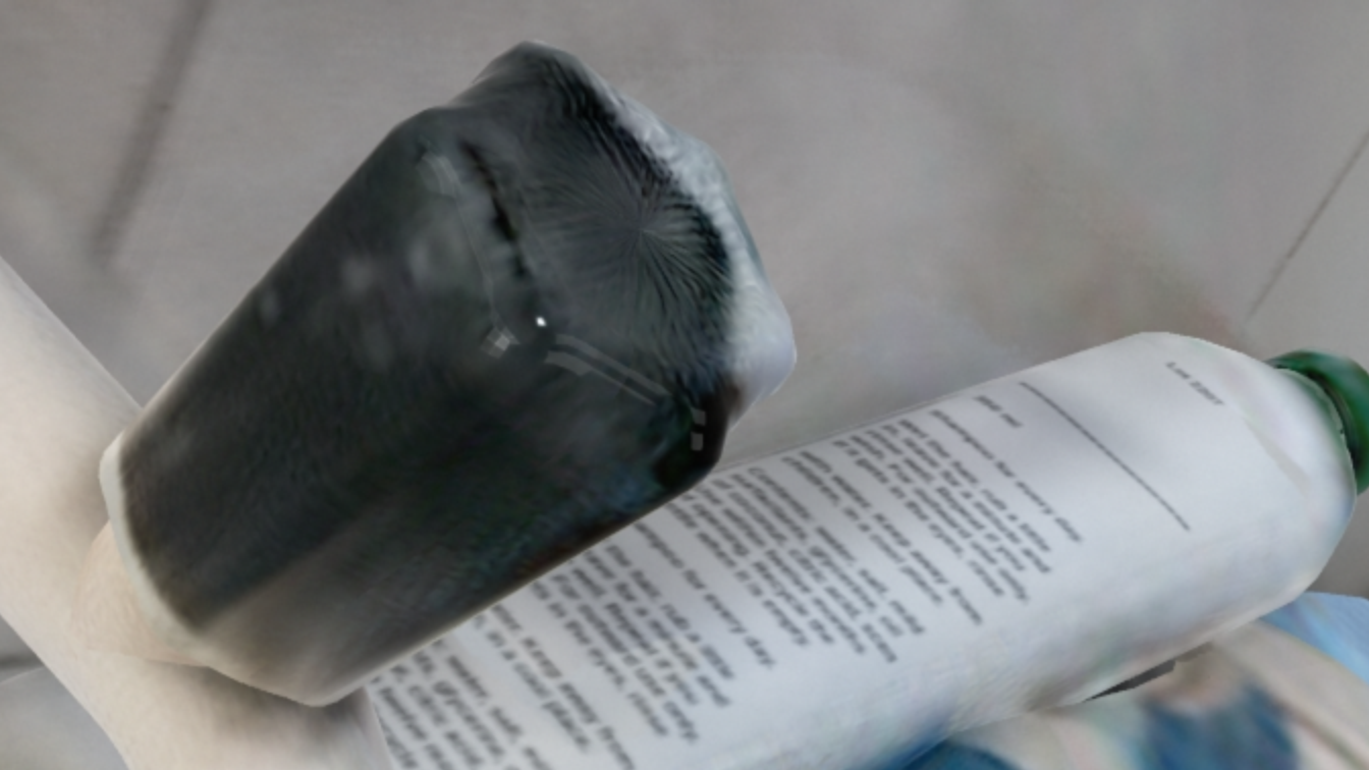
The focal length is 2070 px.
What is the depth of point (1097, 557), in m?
0.35
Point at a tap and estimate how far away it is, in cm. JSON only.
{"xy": [392, 487], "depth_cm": 11.1}
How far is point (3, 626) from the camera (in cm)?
29.1
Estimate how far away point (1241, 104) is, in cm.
44.6
